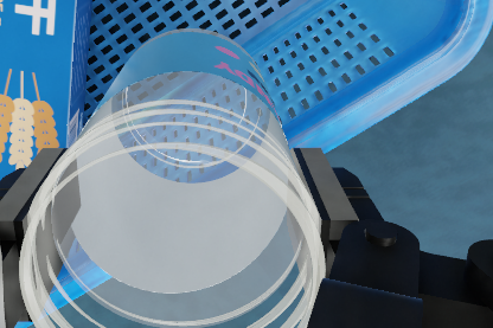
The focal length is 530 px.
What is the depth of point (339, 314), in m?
0.061
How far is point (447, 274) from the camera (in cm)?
8.4
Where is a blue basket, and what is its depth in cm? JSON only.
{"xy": [411, 14], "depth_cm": 25.4}
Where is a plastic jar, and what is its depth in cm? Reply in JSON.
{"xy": [177, 219], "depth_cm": 10.8}
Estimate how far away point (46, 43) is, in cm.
28.1
